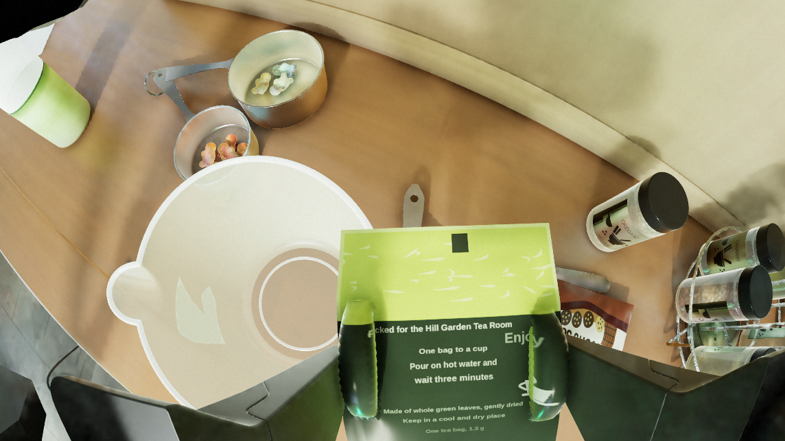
(1) What forward distance along the approach axis separates the fingertips from the small spice jar located at (622, 221) in millimetres? Answer in JSON.
Solution: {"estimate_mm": 143}
(2) How much should the hand move in the plane at right angles to the fingers to point right at the wire spice rack located at (710, 335) in millimetres? Answer in JSON. Count left and down as positive.
Solution: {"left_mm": -296, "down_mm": 91}
(3) Aligning with the small spice jar located at (622, 221). Lateral correction? Vertical correction in millimetres? Answer in JSON. Use signs: + is left and down.
Solution: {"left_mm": -147, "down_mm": -25}
